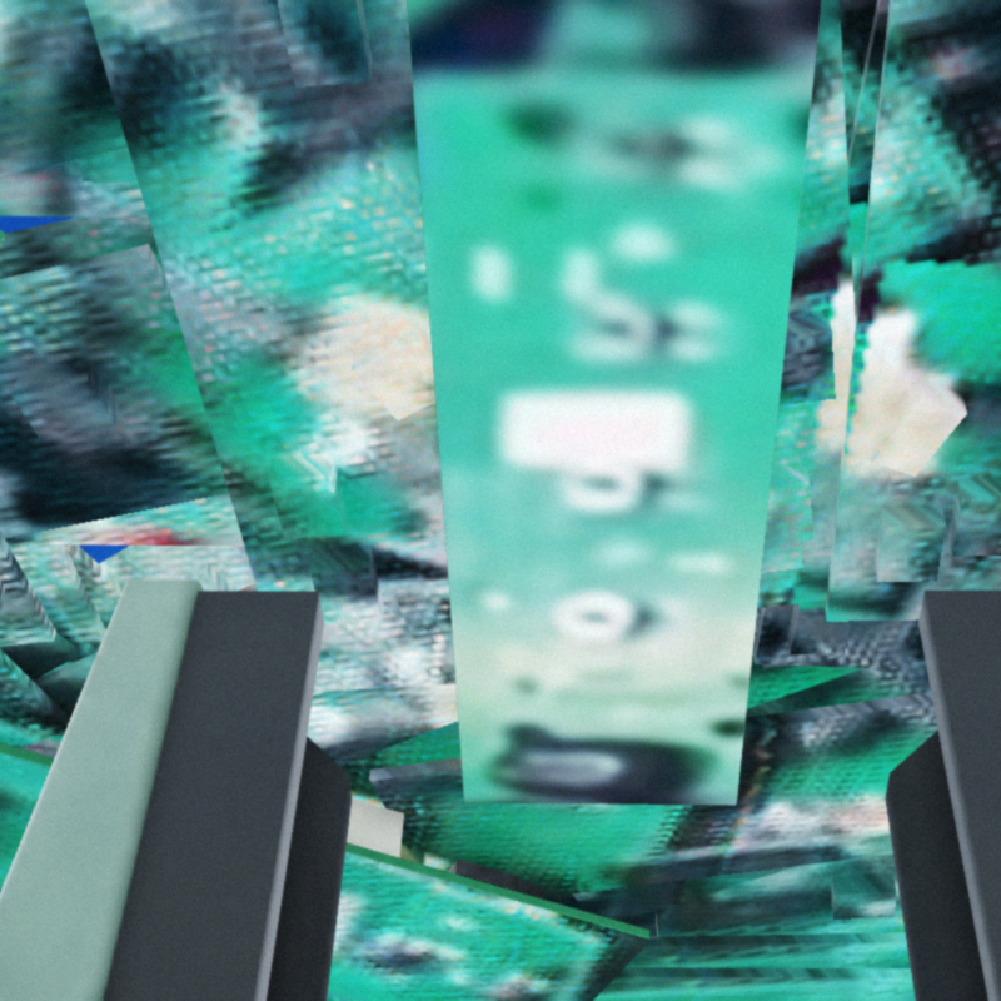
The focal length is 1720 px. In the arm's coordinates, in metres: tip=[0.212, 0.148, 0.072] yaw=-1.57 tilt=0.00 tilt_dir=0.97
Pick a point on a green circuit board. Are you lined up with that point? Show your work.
Green circuit board: at (630, 147)
Going straight down, the gripper lands at: (616, 446)
Error right in the picture: about 0.000 m
Error up in the picture: about 0.027 m
Picture right, in the arm's axes = (cos(yaw), sin(yaw)) = (cos(-1.57), sin(-1.57)) = (0.001, -1.000)
Picture up, in the arm's axes = (-sin(yaw), cos(yaw)) = (1.000, 0.001)
Move = error right * picture right + error up * picture up = 0.000 * (0.001, -1.000) + 0.027 * (1.000, 0.001) = (0.027, 0.000) m
Target = tip + move = (0.212, 0.148) + (0.027, 0.000) = (0.239, 0.148) m
Length of the move = sqrt(0.027^2 + 0.000^2) = 0.027 m
Lined up (within 0.02 m)? 0.027 >= 0.02, so no
